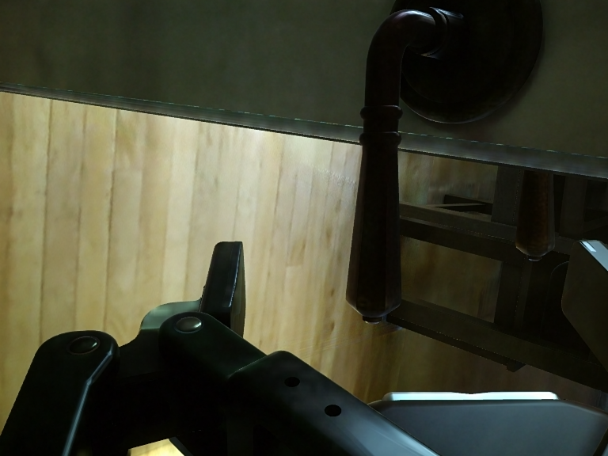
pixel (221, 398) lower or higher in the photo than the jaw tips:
lower
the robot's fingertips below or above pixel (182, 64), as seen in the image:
below
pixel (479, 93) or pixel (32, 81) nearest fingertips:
pixel (479, 93)
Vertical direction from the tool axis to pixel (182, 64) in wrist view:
up
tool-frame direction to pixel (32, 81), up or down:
down
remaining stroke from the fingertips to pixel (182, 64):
23.1 cm
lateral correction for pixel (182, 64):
left
